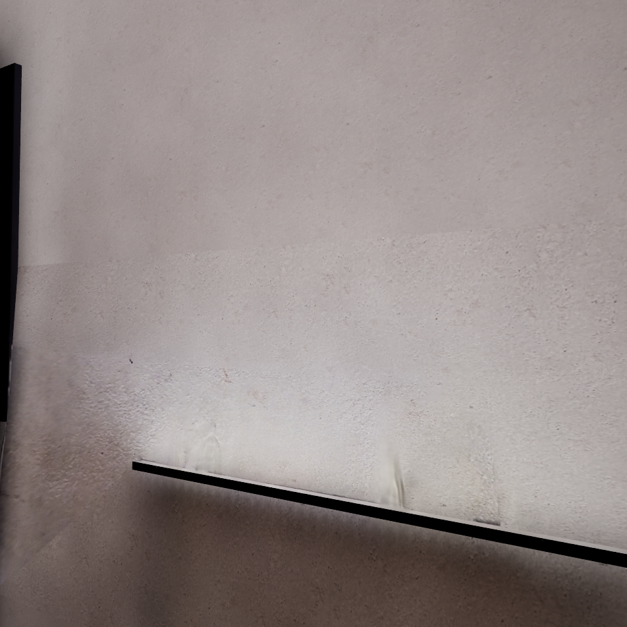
(1) How far is the point at <533, 366> from me, looking through this camera, in centimeters? Roughly is fine.
Solution: 92 cm
(2) the depth at the point at <533, 562>, in centimeters? Roughly is fine.
Solution: 90 cm
(3) What's the depth of the point at <428, 169> in this frame, in centimeters? Roughly is fine.
Solution: 103 cm
